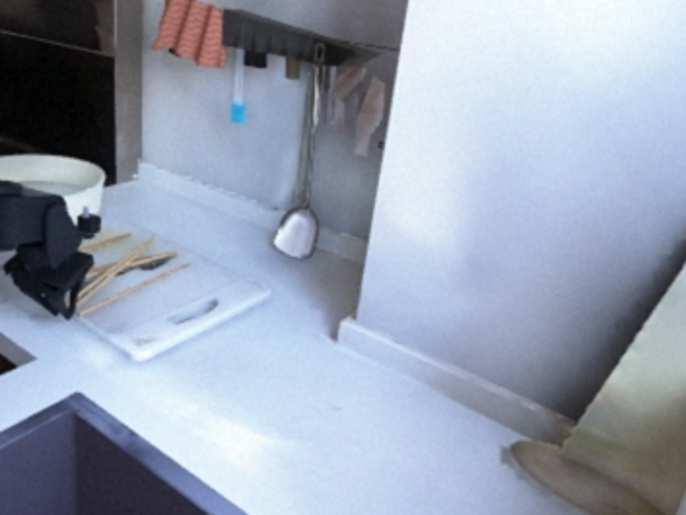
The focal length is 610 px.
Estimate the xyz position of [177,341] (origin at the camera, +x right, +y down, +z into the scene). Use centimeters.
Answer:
(-23.6, 11.7, 85.3)

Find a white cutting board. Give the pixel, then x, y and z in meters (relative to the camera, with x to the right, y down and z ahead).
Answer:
(129, 327), at (-0.306, 0.099, 0.852)

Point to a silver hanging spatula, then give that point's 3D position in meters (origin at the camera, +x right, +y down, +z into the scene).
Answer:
[294,238], at (-0.098, -0.039, 1.166)

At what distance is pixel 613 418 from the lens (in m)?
0.68

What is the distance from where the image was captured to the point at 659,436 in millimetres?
665

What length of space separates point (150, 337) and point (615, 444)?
578 millimetres

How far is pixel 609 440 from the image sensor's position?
69.0cm

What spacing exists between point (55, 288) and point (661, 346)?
0.70m

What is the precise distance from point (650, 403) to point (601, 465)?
0.09 meters

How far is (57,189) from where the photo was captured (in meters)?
1.25

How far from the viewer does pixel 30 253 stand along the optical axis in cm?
73.6

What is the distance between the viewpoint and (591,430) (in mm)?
697

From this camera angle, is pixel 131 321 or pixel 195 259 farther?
pixel 195 259

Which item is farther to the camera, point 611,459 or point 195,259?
point 195,259

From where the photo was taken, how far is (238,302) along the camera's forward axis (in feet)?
3.15

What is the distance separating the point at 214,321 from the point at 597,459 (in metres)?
0.52

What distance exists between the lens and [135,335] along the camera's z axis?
0.84m

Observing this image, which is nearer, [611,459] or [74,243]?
[611,459]

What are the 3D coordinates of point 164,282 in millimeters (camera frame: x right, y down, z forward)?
(-296, 40, 982)
